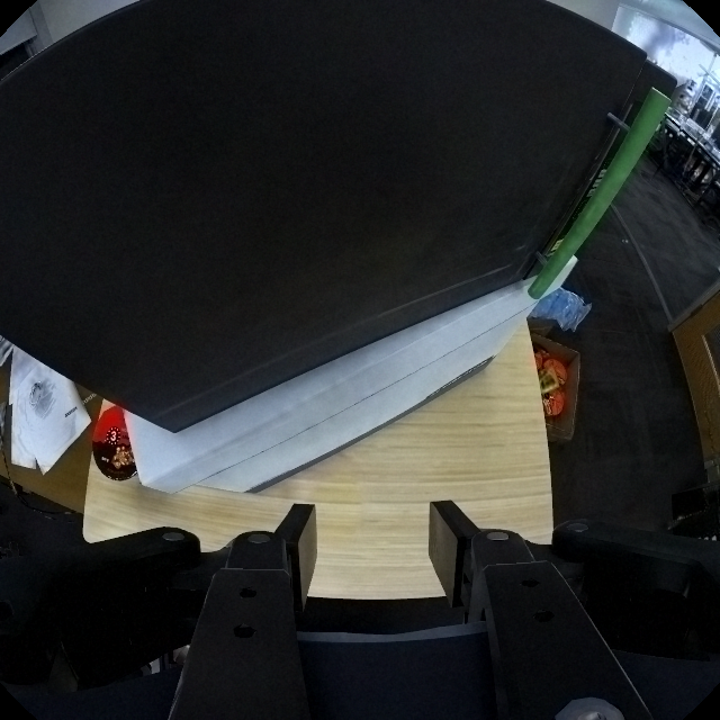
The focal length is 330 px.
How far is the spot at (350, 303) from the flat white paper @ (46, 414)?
~92.4 cm.
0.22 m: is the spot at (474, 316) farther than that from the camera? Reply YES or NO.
YES.
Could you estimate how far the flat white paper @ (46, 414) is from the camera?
~59.3 cm.
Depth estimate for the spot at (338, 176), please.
~11.3 cm.
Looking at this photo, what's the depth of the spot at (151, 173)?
~7.6 cm.
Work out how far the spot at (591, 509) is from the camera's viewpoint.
~118.4 cm.
